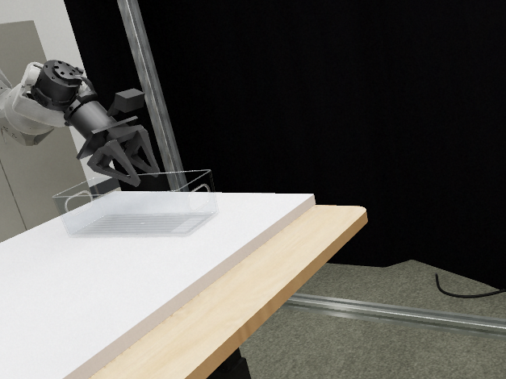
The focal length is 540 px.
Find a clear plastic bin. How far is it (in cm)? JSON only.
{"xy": [186, 191], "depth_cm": 78.8}
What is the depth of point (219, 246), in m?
0.736
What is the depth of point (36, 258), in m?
0.824
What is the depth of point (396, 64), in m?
1.794
